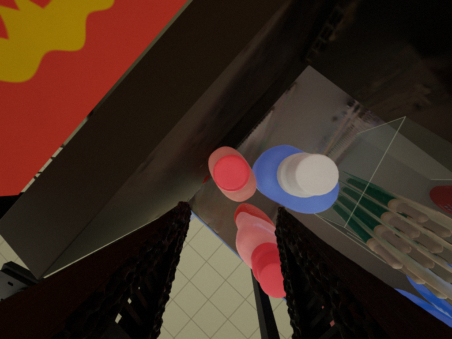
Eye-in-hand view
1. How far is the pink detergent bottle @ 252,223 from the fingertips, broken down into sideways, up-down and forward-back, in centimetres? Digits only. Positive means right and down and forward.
2.4, 6.9, 5.1
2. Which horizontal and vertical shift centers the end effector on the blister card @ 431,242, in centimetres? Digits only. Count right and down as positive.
22.4, 7.9
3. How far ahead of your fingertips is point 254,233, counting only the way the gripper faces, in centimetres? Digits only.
3.1
